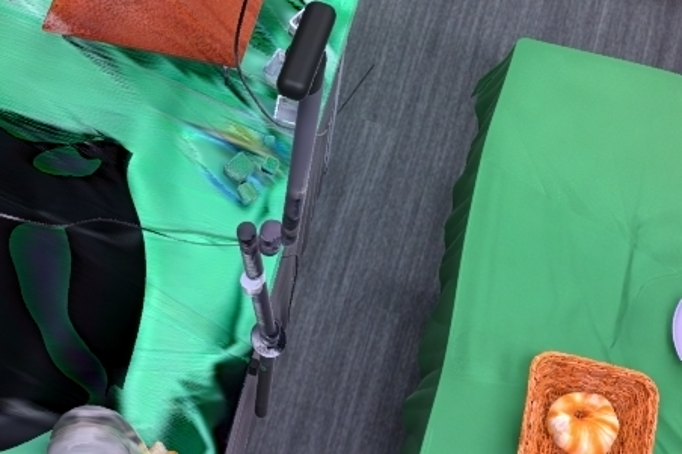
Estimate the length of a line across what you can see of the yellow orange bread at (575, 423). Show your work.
Real span ≈ 10.9 cm
Opposite edges: (546, 423), (618, 423)
Span in pixels = 618 - 546 = 72 px
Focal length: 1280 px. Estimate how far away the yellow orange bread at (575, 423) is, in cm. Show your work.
Distance from the camera = focal length · real span / span in pixels = 1280 · 10.9 / 72 = 193.8 cm
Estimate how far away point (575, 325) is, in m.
2.078
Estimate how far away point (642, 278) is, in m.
2.113
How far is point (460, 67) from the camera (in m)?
3.030
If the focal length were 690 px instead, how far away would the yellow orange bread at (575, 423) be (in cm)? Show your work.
Distance from the camera = focal length · real span / span in pixels = 690 · 10.9 / 72 = 104.5 cm
